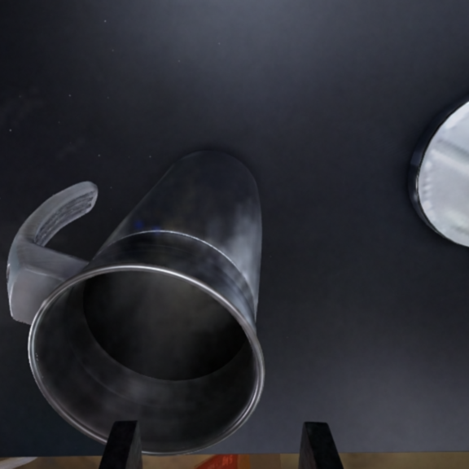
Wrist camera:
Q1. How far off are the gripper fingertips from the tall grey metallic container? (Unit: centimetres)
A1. Approximately 12.4 centimetres.

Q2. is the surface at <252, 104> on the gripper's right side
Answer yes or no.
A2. Yes.

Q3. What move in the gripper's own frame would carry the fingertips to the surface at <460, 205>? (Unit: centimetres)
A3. 20.7 centimetres to the right, 1.9 centimetres up and 20.8 centimetres forward in the hand's frame.

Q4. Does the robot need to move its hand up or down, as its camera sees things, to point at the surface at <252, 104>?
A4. In the picture, up.

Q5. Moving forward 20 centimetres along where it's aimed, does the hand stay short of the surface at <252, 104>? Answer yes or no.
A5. Yes.

